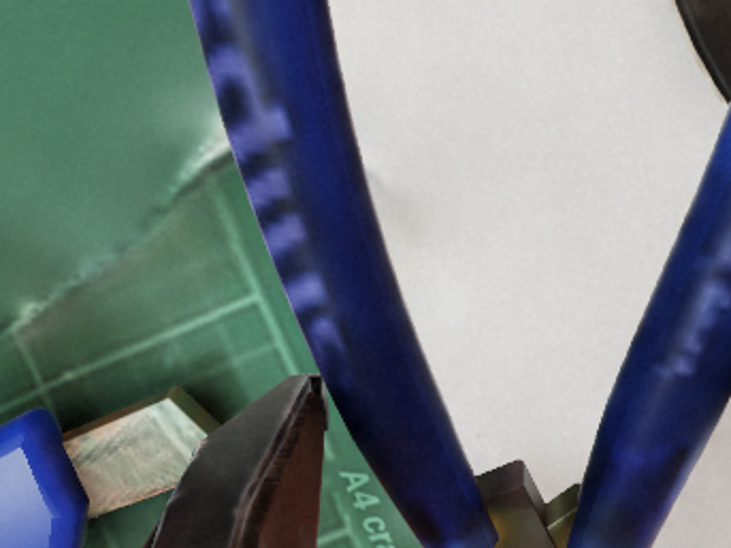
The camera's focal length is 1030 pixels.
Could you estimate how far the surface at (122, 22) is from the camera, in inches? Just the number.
8.2
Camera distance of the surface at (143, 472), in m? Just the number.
0.206
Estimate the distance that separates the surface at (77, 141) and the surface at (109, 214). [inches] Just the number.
0.6
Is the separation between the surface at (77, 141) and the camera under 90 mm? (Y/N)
N
